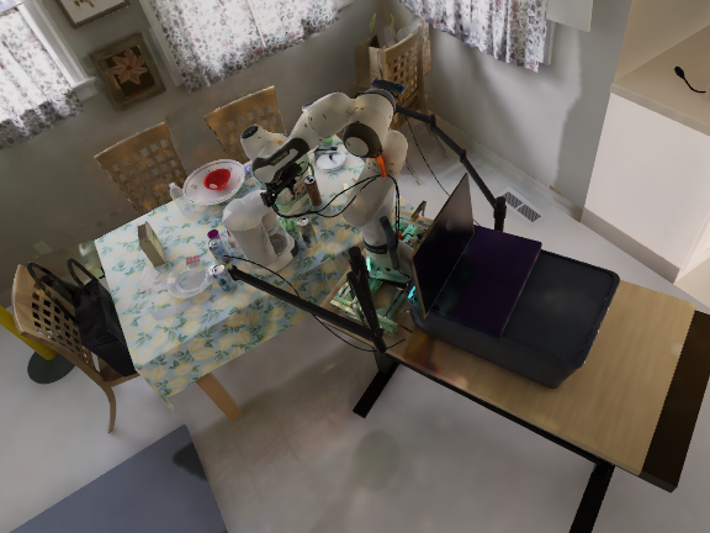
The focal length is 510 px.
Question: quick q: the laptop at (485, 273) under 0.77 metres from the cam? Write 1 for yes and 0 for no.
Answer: 0

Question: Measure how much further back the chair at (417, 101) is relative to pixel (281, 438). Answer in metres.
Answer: 0.9 metres

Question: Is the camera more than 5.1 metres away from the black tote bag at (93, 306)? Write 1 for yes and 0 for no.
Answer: 0

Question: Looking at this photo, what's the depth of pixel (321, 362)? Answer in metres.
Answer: 2.7 metres

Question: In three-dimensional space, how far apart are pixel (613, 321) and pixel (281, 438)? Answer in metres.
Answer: 1.6 metres

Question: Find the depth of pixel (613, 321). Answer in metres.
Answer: 1.7 metres

